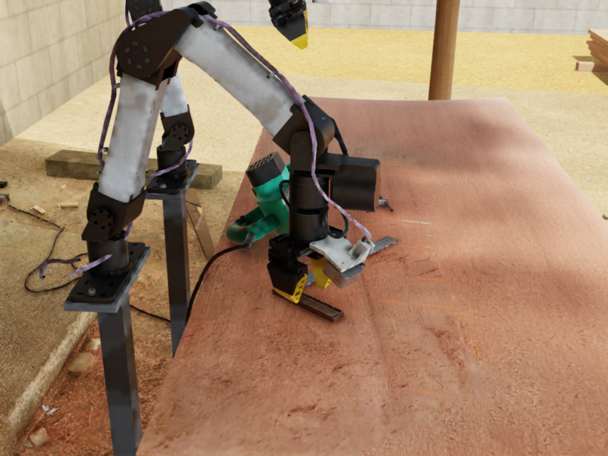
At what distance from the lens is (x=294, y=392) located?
0.925 metres

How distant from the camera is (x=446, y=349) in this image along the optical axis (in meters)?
1.006

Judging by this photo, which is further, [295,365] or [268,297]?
[268,297]

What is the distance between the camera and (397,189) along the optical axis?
62.55 inches

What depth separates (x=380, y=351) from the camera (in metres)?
1.009

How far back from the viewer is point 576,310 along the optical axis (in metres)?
1.089

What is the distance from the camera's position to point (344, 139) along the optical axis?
1.932 meters

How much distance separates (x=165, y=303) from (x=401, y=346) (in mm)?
1618

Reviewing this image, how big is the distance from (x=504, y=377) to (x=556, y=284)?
11.28 inches

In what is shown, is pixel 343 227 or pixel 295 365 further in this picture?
pixel 343 227

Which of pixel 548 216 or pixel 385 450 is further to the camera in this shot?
pixel 548 216

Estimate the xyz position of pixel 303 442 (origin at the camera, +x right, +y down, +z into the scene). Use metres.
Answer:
(-0.001, 0.244, 0.838)

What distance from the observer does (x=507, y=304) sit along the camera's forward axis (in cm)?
110.8

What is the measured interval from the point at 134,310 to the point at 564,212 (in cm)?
151.6

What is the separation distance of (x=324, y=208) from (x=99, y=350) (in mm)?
1432

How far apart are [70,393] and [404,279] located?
1281 mm

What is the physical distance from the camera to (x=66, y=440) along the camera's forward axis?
6.266ft

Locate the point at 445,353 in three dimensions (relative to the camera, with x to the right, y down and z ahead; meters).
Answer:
(0.191, 0.170, 0.997)

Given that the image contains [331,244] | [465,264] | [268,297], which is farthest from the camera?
[465,264]

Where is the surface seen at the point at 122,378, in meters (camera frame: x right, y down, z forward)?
(-0.310, 0.257, 1.258)

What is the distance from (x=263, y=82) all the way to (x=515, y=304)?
498mm

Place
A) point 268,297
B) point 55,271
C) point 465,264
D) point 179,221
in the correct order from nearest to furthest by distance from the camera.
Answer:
point 268,297
point 465,264
point 179,221
point 55,271

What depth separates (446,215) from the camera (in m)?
1.447
